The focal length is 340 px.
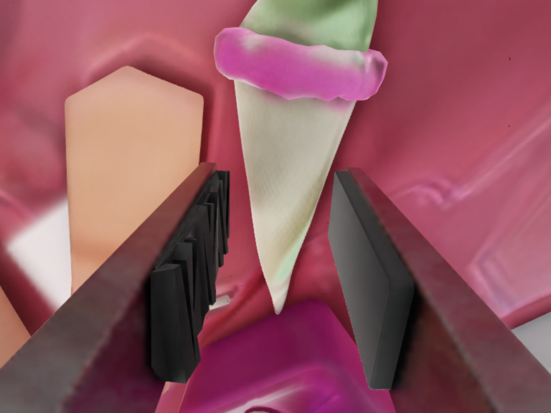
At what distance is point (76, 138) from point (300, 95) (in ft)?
0.237

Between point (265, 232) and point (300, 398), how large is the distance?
0.160ft

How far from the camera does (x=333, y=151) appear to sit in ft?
0.282

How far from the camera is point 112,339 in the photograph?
3.3cm

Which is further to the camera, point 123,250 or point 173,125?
point 173,125

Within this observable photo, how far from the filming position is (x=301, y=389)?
0.095m

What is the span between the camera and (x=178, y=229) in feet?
0.173

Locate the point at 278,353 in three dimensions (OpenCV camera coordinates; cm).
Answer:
(0.1, 4.6, 10.5)

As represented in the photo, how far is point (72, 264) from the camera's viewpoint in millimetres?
118

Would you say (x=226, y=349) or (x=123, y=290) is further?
(x=226, y=349)

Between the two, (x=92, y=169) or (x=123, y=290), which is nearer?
(x=123, y=290)

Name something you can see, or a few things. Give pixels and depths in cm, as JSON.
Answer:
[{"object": "cream cone", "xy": [280, 80], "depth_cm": 6.7}]

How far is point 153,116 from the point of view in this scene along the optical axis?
0.323 ft

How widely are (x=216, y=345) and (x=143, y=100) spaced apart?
0.090 meters

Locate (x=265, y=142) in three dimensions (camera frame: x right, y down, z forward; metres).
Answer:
(-0.002, -0.015, 0.079)

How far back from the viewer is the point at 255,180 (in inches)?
3.44

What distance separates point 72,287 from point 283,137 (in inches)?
3.82

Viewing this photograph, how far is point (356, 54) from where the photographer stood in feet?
0.222
